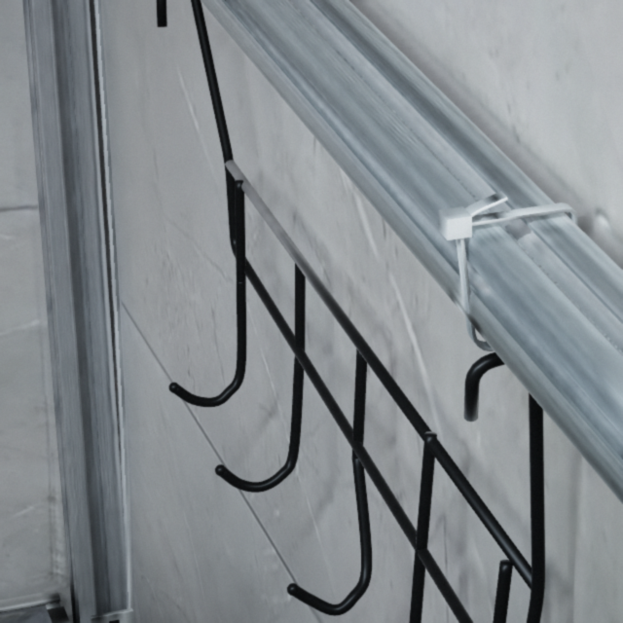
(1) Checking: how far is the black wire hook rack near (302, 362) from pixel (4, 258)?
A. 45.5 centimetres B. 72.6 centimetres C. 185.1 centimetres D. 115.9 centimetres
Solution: A.
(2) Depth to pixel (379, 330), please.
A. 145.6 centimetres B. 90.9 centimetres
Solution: B.
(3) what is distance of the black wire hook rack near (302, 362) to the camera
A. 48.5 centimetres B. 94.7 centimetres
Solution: B.
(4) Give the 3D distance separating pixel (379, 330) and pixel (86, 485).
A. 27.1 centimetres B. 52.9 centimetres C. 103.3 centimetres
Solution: B.
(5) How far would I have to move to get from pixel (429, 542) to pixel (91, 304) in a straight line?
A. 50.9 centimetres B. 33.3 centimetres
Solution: A.
